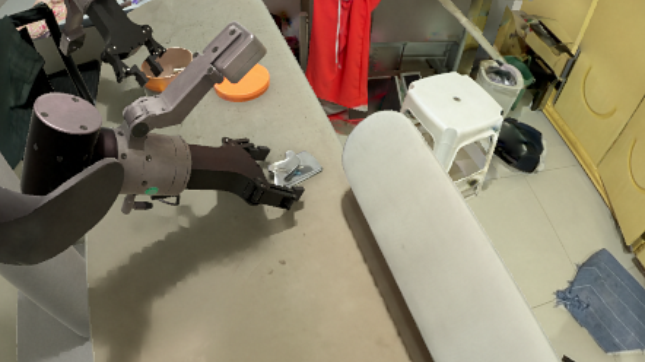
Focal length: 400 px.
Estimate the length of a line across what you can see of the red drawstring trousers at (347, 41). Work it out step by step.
Actual span ≈ 21.5 cm
Edge pixels: (311, 36), (370, 45)
Span in pixels = sqrt((370 - 311)^2 + (45 - 36)^2) = 60 px
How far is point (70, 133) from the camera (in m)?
0.235
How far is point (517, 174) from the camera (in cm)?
167.8
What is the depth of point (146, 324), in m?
0.354
